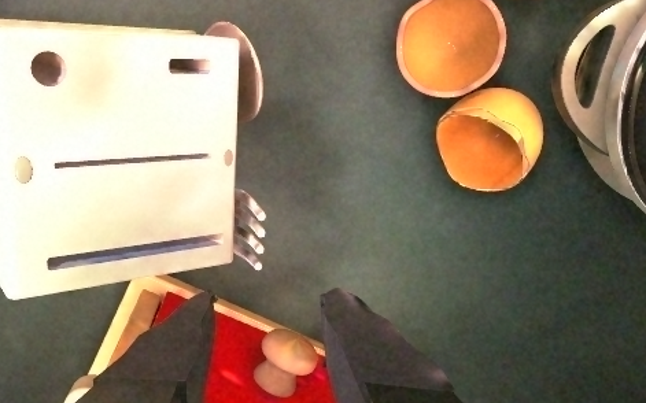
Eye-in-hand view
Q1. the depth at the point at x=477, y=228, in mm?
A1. About 300 mm

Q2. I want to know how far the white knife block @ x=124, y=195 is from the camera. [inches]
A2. About 6.3 in

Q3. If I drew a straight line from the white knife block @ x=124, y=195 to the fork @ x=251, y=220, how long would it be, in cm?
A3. About 4.7 cm

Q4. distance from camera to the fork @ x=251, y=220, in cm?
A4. About 19.5 cm

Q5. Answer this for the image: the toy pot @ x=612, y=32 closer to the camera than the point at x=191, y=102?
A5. No

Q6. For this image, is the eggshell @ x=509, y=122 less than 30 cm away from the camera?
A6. Yes

